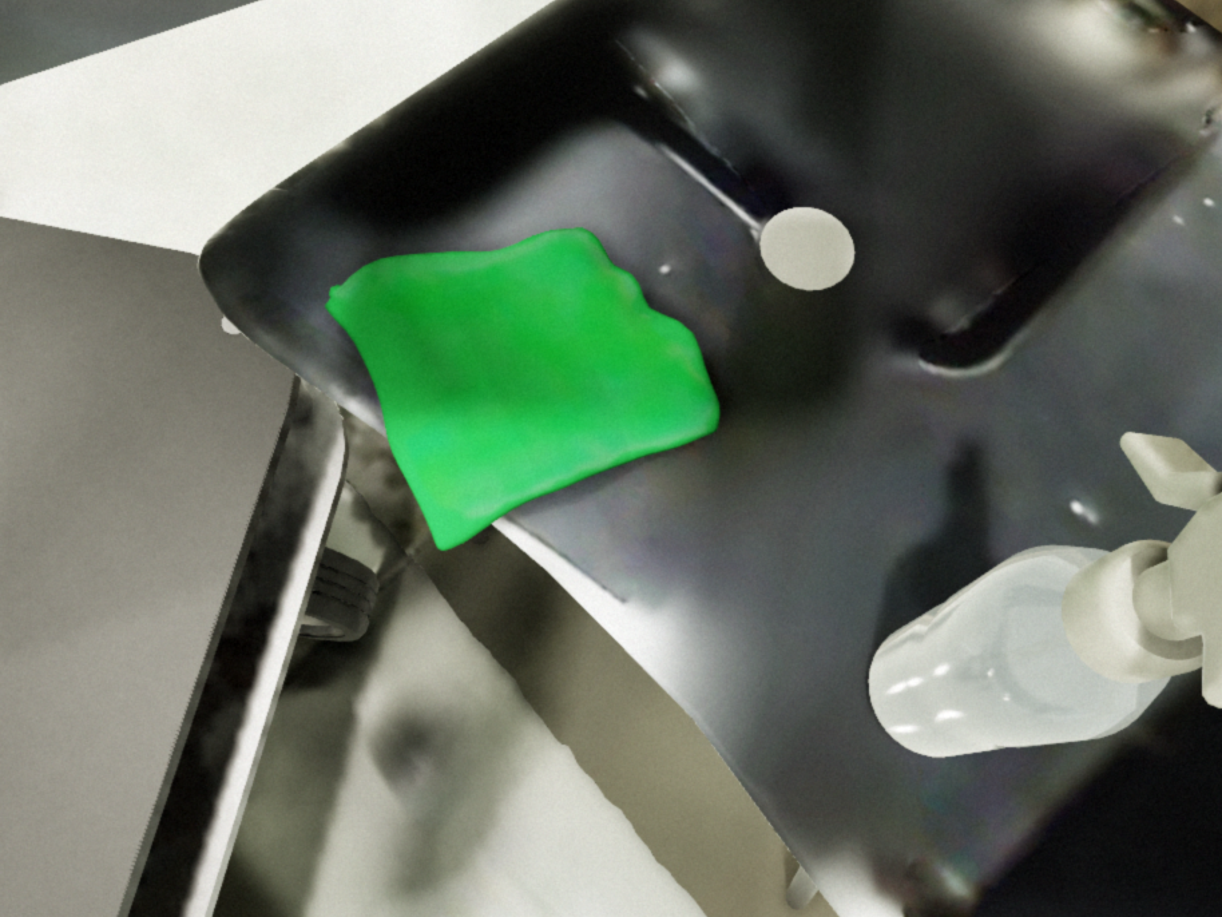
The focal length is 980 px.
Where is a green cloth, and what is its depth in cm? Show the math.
Position in the image: (496, 435)
Opposite edges: (383, 417), (646, 302)
Size in the image = √((646 - 383)² + (417 - 302)²) = 287 px
Physical size ≈ 10.8 cm
Depth = focal length × physical size / size in the image = 980 × 10.8 / 287 = 36.9 cm
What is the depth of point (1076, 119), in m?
0.443
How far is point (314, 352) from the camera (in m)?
0.372
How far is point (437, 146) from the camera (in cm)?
41.0
